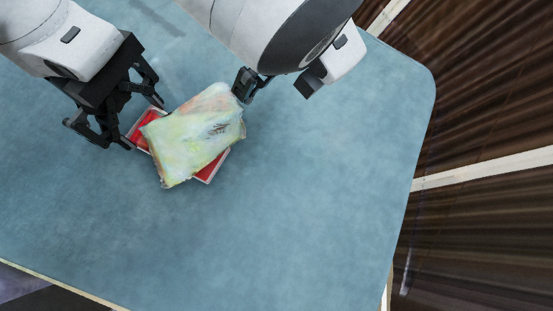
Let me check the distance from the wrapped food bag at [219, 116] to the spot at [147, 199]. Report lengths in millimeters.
180 mm

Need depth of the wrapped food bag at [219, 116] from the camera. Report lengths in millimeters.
480 mm

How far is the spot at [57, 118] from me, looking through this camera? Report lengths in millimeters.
468 mm

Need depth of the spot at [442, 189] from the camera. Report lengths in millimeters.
923 mm

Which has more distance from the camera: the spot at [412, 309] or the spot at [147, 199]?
The spot at [412, 309]

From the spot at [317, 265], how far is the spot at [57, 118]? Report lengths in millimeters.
502 mm

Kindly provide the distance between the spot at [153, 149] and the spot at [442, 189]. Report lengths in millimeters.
870 mm

